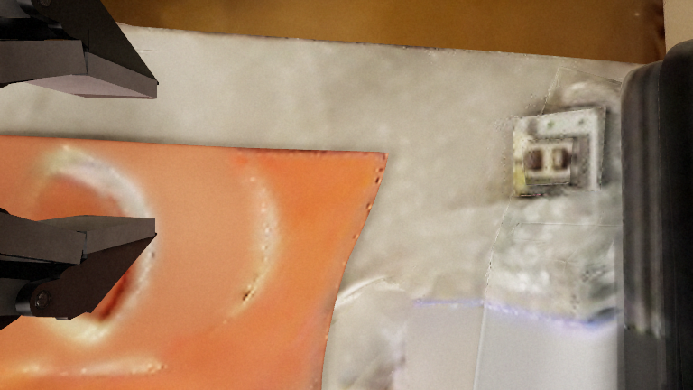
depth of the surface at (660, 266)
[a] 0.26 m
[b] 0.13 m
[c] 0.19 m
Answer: c
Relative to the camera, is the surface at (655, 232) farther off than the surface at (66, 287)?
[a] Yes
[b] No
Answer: a
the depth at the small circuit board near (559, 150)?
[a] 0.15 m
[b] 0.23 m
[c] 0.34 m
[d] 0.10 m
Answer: b
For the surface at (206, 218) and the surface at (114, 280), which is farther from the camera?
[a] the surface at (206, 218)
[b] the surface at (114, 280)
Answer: a
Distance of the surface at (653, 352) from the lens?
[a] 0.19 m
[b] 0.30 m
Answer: a
